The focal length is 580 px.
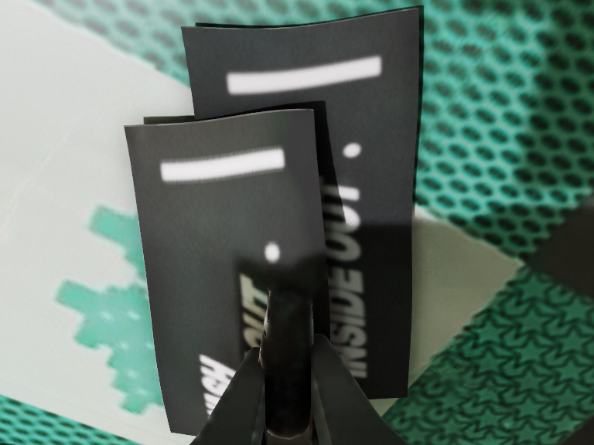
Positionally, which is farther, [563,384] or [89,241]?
[563,384]

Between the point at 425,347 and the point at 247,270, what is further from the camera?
the point at 425,347

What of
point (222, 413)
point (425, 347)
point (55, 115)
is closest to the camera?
point (222, 413)

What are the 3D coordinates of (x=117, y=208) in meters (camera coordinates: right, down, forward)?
(-0.037, -0.003, 0.118)

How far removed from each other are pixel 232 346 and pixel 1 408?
0.070 m

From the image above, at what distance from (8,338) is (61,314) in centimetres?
1.6

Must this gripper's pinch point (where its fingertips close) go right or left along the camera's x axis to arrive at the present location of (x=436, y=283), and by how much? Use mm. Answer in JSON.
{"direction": "right", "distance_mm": 33}

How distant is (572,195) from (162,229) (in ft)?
0.270

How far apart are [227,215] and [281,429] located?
0.133ft

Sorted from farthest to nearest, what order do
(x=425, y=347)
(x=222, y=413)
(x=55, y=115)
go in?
1. (x=425, y=347)
2. (x=55, y=115)
3. (x=222, y=413)

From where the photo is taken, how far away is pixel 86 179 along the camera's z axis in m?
0.114

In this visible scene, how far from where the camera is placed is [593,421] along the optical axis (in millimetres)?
151

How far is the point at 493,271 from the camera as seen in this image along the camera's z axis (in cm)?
12.6

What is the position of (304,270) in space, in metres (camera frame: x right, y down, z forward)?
(0.001, 0.009, 0.105)

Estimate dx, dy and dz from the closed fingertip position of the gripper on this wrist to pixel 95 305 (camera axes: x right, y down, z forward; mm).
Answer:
(-44, -10, 14)

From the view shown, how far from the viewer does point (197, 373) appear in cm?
13.1

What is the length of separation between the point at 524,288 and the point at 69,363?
108 millimetres

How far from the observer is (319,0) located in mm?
97

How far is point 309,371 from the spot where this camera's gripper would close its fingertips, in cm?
1.3

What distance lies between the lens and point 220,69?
3.89 inches

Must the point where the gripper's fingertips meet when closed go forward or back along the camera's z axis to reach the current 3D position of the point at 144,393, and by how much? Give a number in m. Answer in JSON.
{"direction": "forward", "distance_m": 0.029}

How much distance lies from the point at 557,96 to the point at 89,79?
0.280 feet

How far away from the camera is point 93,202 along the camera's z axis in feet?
0.383

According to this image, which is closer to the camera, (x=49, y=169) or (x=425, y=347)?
(x=49, y=169)

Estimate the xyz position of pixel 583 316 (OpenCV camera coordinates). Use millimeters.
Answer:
(66, 22, 133)

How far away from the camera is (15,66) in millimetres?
103

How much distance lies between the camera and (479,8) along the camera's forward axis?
3.85 inches
